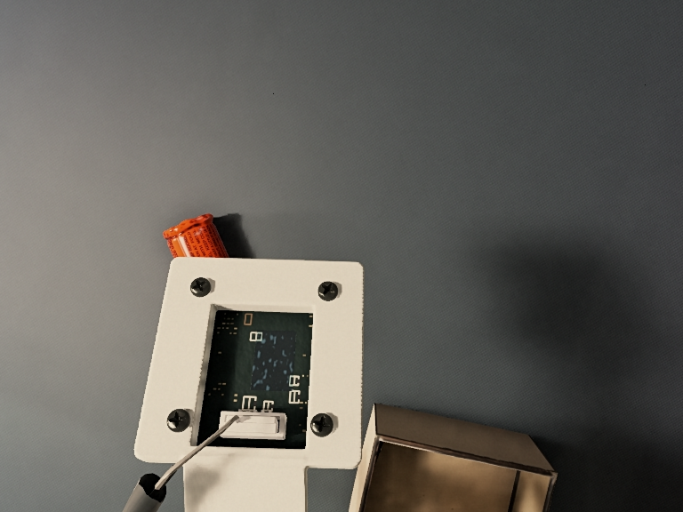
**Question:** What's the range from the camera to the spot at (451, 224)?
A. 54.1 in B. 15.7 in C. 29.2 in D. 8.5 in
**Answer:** D

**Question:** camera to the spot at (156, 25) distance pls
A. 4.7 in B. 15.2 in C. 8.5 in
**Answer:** C

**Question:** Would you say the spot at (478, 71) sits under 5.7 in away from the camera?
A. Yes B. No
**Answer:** B

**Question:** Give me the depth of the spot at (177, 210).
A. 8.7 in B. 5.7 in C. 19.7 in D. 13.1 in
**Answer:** A

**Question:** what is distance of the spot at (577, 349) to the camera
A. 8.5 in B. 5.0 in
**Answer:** A

